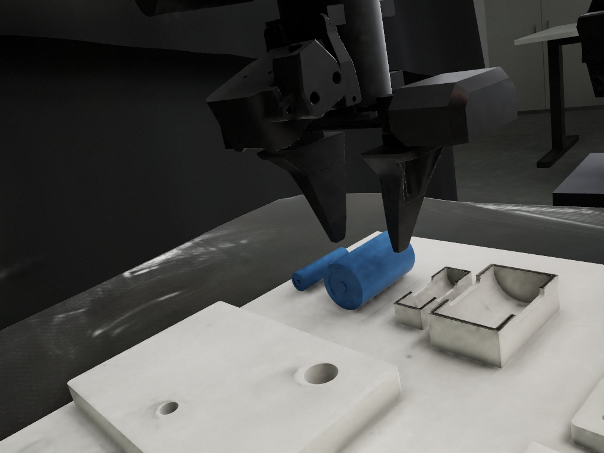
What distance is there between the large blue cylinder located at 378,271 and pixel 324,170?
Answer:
0.076 m.
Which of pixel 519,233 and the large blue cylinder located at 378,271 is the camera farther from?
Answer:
Pixel 519,233.
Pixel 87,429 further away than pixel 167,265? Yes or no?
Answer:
No.
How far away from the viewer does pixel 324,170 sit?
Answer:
0.359 m.
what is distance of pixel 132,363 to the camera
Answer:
0.304 m.
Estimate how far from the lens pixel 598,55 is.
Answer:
0.459 m.
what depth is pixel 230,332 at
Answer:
0.316 m.
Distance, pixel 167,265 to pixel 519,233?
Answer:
0.309 m.
